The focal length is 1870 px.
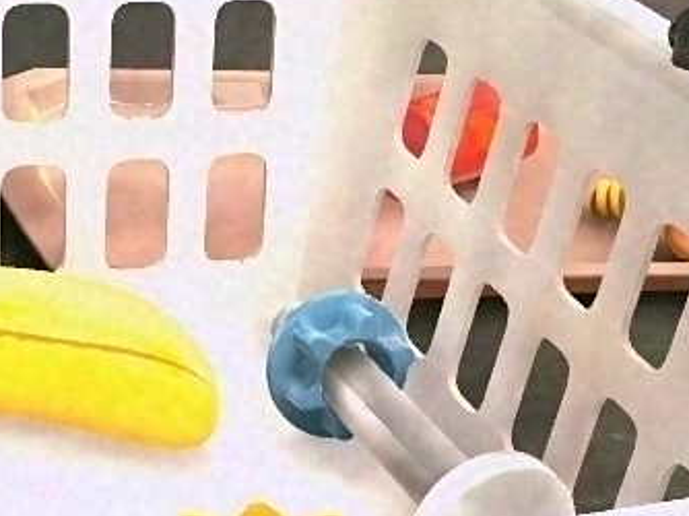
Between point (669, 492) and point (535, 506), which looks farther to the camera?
point (669, 492)

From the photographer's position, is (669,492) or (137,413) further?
(669,492)

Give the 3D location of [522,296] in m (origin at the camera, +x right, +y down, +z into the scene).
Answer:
(0.037, 0.008, 0.389)

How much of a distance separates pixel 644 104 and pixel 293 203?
125 mm

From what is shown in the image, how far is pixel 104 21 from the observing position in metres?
0.423

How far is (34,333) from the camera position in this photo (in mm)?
397

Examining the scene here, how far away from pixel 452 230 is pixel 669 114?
0.078m

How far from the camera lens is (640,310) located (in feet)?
1.689

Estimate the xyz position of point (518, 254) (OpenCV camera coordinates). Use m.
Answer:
(0.036, -0.001, 0.391)

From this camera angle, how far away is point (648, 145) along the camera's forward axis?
354 millimetres

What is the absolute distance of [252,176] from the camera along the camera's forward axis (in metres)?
0.555

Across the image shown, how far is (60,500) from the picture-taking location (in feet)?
1.265

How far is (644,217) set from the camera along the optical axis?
35.4cm

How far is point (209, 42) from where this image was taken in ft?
1.429

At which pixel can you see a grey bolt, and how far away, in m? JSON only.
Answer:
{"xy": [343, 384], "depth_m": 0.405}

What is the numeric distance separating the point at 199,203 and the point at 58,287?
0.166 ft

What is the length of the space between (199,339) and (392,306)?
0.167ft

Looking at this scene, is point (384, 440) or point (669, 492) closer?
point (384, 440)
